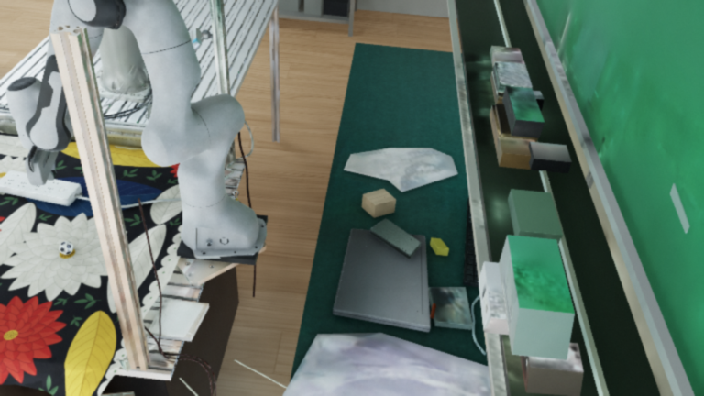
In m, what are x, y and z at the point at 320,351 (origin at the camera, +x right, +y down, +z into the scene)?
(-0.071, 0.345, 1.355)

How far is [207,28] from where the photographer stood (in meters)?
2.446

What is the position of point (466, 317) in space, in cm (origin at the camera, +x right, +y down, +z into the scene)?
(27.5, 28.9, 145.4)

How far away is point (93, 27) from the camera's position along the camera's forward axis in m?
1.337

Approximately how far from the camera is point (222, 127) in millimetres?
1377

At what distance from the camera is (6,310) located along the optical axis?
4.642ft

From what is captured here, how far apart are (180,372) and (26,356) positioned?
1.247 ft

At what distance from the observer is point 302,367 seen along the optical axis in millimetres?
1327

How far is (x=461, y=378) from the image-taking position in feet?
4.299

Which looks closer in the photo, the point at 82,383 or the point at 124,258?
the point at 124,258

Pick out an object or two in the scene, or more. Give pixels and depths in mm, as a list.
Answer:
- light tan box (372,200): 1715 mm
- grey-green rectangular block (394,235): 1624 mm
- shut laptop (373,267): 1556 mm
- plastic sheet (374,162): 1906 mm

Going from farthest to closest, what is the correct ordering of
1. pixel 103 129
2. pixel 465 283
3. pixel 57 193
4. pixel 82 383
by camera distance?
1. pixel 57 193
2. pixel 465 283
3. pixel 82 383
4. pixel 103 129

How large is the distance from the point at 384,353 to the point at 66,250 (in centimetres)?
85.5

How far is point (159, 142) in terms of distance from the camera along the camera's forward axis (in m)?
1.289

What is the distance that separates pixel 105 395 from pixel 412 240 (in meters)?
0.828

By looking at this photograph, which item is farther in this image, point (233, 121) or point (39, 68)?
point (39, 68)

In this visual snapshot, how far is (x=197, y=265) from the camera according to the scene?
5.058ft

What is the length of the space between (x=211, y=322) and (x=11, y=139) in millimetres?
863
